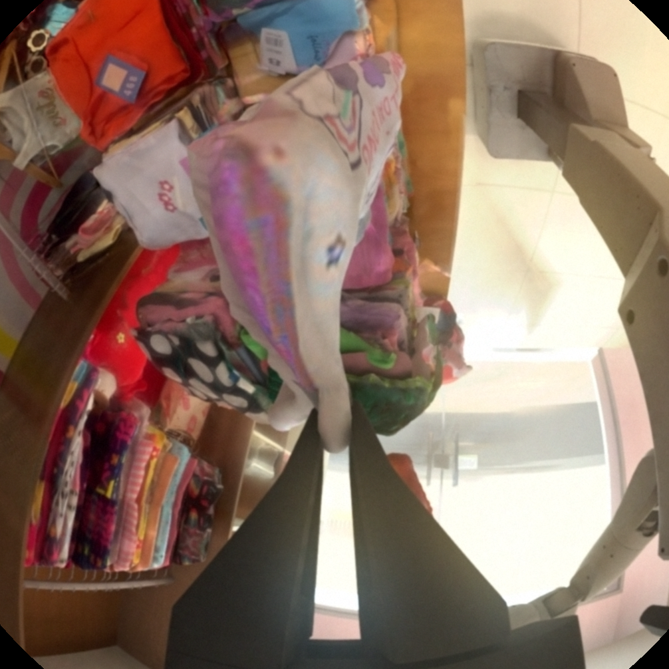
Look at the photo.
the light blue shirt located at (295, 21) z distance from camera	231 mm.
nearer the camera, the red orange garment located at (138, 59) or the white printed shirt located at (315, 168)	The white printed shirt.
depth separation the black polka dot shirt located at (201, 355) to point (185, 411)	678 mm.
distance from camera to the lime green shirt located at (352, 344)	327 mm.
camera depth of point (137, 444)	692 mm.
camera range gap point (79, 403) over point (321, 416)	408 mm.
